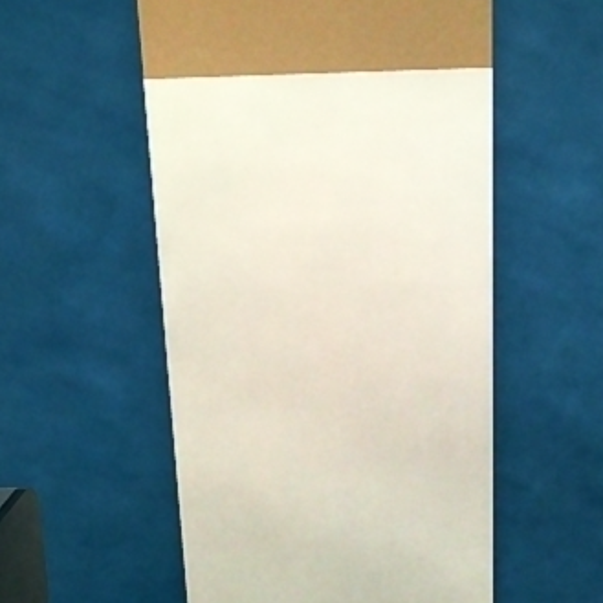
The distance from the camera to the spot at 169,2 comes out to 19.8 cm.
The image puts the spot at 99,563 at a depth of 22.5 cm.
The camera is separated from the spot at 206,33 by 19.8 cm.
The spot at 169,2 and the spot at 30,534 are 10.8 cm apart.
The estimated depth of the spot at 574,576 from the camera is 21.8 cm.
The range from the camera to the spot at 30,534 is 14.0 cm.
